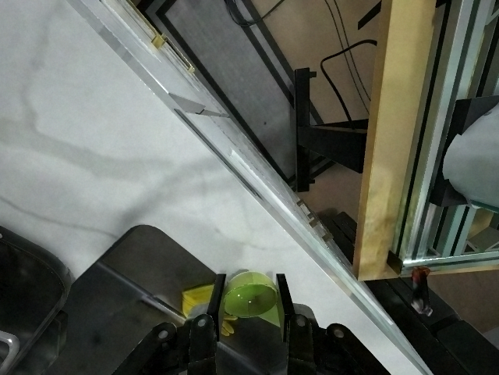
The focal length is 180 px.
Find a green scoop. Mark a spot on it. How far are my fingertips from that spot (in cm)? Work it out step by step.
Where the fingertips would meet: pixel (250, 284), depth: about 14.6 cm
Green scoop: pixel (261, 296), depth: about 14.8 cm
Ahead = object depth - fingertip depth = 14.8 - 14.6 = 0.2 cm
Right of the fingertips: about 0.9 cm
Down from the fingertips: about 1.1 cm
Total distance = sqrt(ahead^2 + right^2 + down^2) = sqrt(0.2^2 + 0.9^2 + 1.1^2) = 1.4 cm
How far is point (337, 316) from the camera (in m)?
0.21
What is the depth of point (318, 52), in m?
0.91
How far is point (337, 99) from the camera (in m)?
0.99
